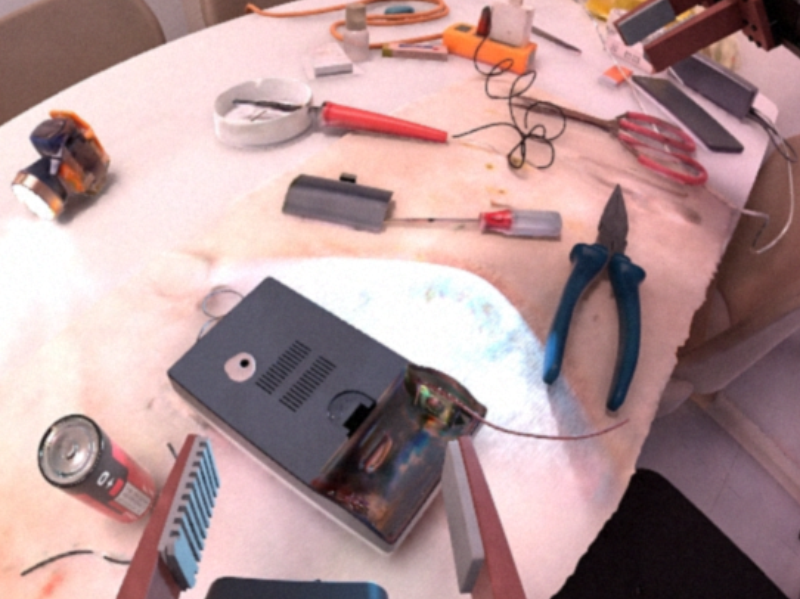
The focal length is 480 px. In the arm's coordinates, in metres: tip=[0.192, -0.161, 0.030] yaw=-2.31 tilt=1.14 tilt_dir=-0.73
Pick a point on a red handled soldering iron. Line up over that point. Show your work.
Red handled soldering iron: pixel (335, 117)
Going straight down, the gripper lands at: (334, 498)
Error right in the picture ~ -0.008 m
Error up in the picture ~ 0.304 m
Picture right, in the arm's axes = (cos(yaw), sin(yaw)) = (cos(-2.31), sin(-2.31)) = (-0.674, -0.739)
Picture up, in the arm's axes = (-sin(yaw), cos(yaw)) = (0.739, -0.674)
Move = error right * picture right + error up * picture up = -0.008 * (-0.674, -0.739) + 0.304 * (0.739, -0.674) = (0.230, -0.199) m
New position = tip + move = (0.192, -0.161) + (0.230, -0.199) = (0.422, -0.360) m
Length of the move = sqrt(0.230**2 + (-0.199)**2) = 0.304 m
Lined up to begin with (within 0.02 m)? 0.304 >= 0.02, so no
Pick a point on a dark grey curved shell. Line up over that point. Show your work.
Dark grey curved shell: pixel (332, 208)
Going straight down, the gripper lands at: (334, 498)
Error right in the picture ~ -0.007 m
Error up in the picture ~ 0.196 m
Picture right, in the arm's axes = (cos(yaw), sin(yaw)) = (cos(-2.31), sin(-2.31)) = (-0.674, -0.739)
Picture up, in the arm's axes = (-sin(yaw), cos(yaw)) = (0.739, -0.674)
Move = error right * picture right + error up * picture up = -0.007 * (-0.674, -0.739) + 0.196 * (0.739, -0.674) = (0.150, -0.127) m
New position = tip + move = (0.192, -0.161) + (0.150, -0.127) = (0.342, -0.288) m
Length of the move = sqrt(0.150**2 + (-0.127)**2) = 0.197 m
Lined up to begin with (within 0.02 m)? 0.197 >= 0.02, so no
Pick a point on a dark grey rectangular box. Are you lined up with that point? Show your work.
Dark grey rectangular box: pixel (328, 399)
Going straight down, the gripper lands at: (334, 498)
Error right in the picture ~ -0.004 m
Error up in the picture ~ 0.044 m
Picture right, in the arm's axes = (cos(yaw), sin(yaw)) = (cos(-2.31), sin(-2.31)) = (-0.674, -0.739)
Picture up, in the arm's axes = (-sin(yaw), cos(yaw)) = (0.739, -0.674)
Move = error right * picture right + error up * picture up = -0.004 * (-0.674, -0.739) + 0.044 * (0.739, -0.674) = (0.035, -0.027) m
New position = tip + move = (0.192, -0.161) + (0.035, -0.027) = (0.227, -0.188) m
Length of the move = sqrt(0.035**2 + (-0.027)**2) = 0.044 m
Lined up (within 0.02 m)? 0.044 >= 0.02, so no
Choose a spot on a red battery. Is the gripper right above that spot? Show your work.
Red battery: pixel (76, 444)
Going straight down, the gripper lands at: (334, 498)
Error right in the picture ~ -0.100 m
Error up in the picture ~ 0.009 m
Picture right, in the arm's axes = (cos(yaw), sin(yaw)) = (cos(-2.31), sin(-2.31)) = (-0.674, -0.739)
Picture up, in the arm's axes = (-sin(yaw), cos(yaw)) = (0.739, -0.674)
Move = error right * picture right + error up * picture up = -0.100 * (-0.674, -0.739) + 0.009 * (0.739, -0.674) = (0.074, 0.068) m
New position = tip + move = (0.192, -0.161) + (0.074, 0.068) = (0.266, -0.093) m
Length of the move = sqrt(0.074**2 + 0.068**2) = 0.100 m
Lined up (within 0.02 m)? 0.100 >= 0.02, so no
